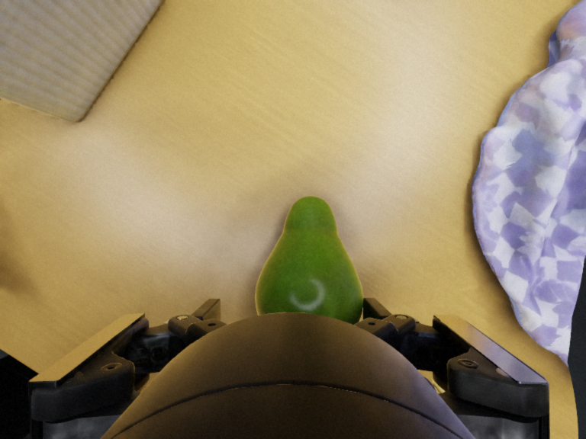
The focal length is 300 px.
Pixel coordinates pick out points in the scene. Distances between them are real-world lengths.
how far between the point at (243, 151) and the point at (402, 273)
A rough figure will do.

15 cm

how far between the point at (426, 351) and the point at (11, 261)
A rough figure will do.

29 cm

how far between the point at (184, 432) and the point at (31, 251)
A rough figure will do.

27 cm

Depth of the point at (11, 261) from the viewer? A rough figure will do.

23 cm

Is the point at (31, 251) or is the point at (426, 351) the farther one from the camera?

the point at (31, 251)

